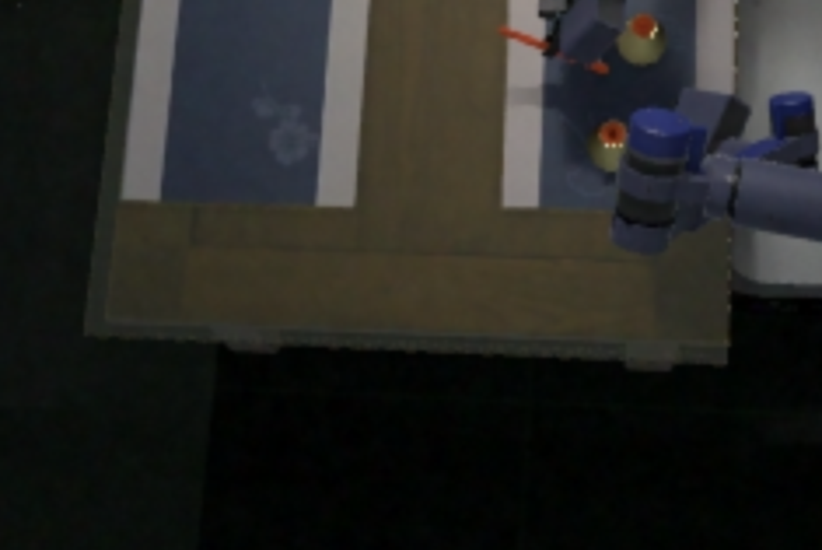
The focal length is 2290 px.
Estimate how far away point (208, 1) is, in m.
3.059
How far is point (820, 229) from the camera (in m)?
2.375
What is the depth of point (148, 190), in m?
2.976
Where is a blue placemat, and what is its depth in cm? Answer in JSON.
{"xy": [253, 82], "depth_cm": 302.8}
